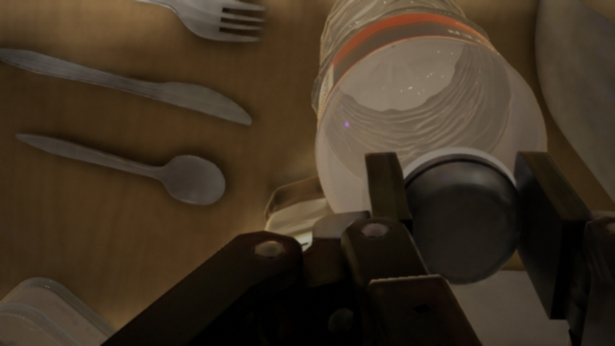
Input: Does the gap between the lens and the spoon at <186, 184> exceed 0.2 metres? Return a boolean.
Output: True
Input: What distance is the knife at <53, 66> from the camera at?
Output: Approximately 0.435 metres
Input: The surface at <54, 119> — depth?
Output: Approximately 0.452 metres
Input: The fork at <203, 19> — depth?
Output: Approximately 0.407 metres
